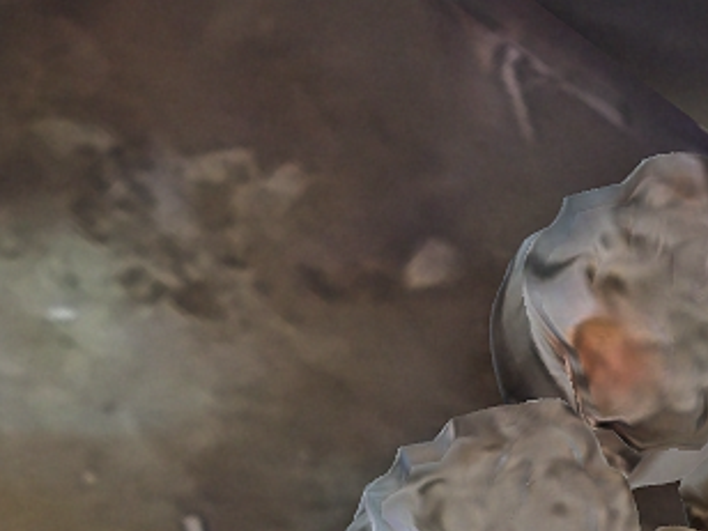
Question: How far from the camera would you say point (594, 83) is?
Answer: About 0.616 m from the camera.

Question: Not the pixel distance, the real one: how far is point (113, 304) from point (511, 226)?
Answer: It comes to 0.053 m.

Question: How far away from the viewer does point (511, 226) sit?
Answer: Close to 0.606 m.

